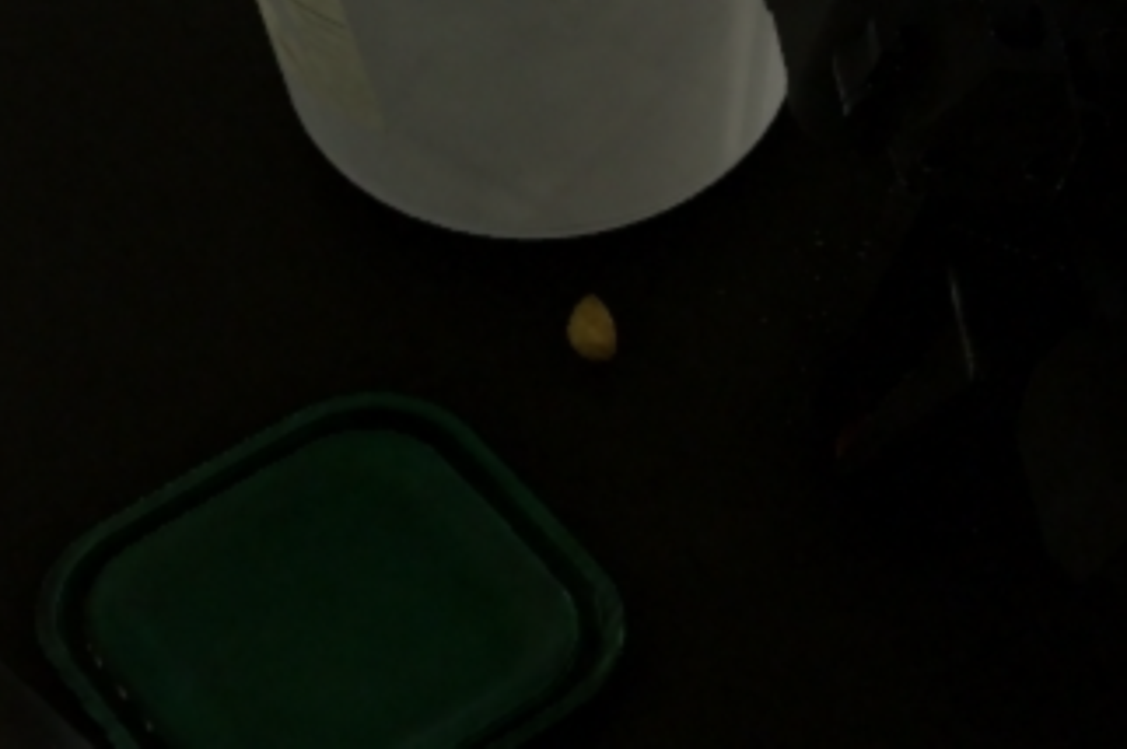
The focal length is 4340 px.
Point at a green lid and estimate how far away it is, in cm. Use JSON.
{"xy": [330, 551], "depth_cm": 82.7}
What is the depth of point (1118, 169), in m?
0.735
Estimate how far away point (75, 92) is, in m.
0.923
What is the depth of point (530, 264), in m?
0.876
